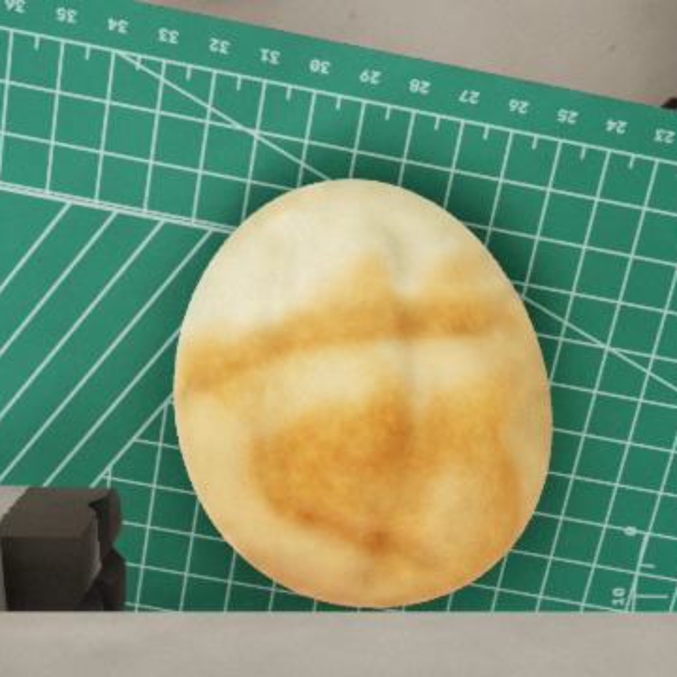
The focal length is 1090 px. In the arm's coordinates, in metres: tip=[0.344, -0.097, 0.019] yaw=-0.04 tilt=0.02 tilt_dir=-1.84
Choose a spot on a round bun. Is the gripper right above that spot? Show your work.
Round bun: at (318, 429)
Where the gripper would land: (426, 384)
Gap right in the picture ≈ -0.019 m
Gap up in the picture ≈ -0.006 m
Picture right, in the arm's axes = (cos(yaw), sin(yaw)) = (cos(-0.04), sin(-0.04)) = (0.999, -0.040)
Picture up, in the arm's axes = (-sin(yaw), cos(yaw)) = (0.040, 0.999)
Move = gap right · picture right + gap up · picture up = -0.019 · (0.999, -0.040) + (-0.006) · (0.040, 0.999) = (-0.019, -0.005) m
Target = tip + move = (0.344, -0.097) + (-0.019, -0.005) = (0.325, -0.102) m
Distance to move = √((-0.019)² + (-0.005)²) = 0.01965 m
Lined up (within 0.02 m)? 0.01965 < 0.02, so yes
